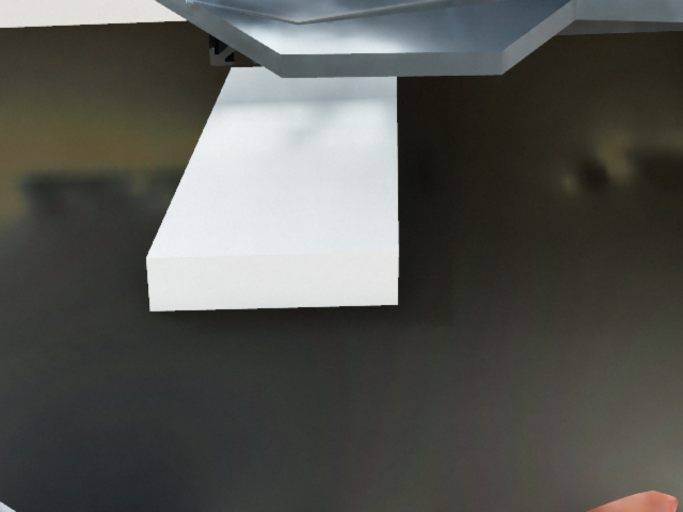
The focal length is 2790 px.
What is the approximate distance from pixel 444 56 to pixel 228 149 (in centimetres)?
34.1

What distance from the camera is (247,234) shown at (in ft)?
3.631

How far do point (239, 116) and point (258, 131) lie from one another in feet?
0.040

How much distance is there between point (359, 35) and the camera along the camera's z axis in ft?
2.662

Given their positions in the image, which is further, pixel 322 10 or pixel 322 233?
pixel 322 233

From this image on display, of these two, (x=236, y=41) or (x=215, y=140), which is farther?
(x=215, y=140)

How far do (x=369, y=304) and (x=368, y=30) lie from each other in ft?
1.044

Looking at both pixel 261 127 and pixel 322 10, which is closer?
pixel 322 10

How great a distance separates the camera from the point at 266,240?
110.4cm

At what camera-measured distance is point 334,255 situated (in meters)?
1.100

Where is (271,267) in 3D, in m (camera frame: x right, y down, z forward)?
(-0.028, 0.004, 1.103)

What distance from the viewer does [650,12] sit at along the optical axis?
0.834 m

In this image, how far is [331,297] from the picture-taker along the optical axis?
3.662 ft

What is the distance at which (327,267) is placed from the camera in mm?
1104

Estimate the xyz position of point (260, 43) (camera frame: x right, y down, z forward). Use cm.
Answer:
(-2.3, -6.2, 80.7)

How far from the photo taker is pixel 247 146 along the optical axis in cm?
114.3

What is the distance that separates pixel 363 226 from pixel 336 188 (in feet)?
0.081
